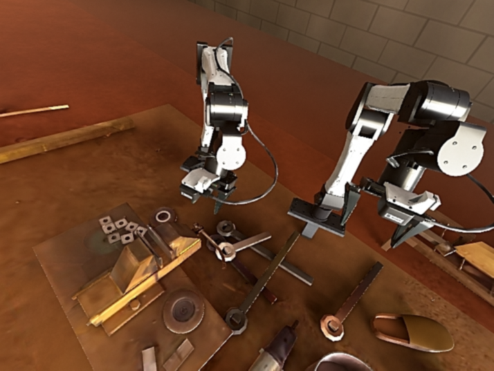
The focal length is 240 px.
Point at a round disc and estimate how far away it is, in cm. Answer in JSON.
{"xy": [177, 317], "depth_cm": 58.5}
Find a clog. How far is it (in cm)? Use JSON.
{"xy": [425, 339], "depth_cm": 70.1}
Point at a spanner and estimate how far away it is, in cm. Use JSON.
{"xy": [242, 308], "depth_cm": 70.5}
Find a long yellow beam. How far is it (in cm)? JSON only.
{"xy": [4, 154], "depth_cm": 97.5}
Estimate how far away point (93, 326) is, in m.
0.55
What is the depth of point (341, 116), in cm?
175.4
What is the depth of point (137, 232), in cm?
59.2
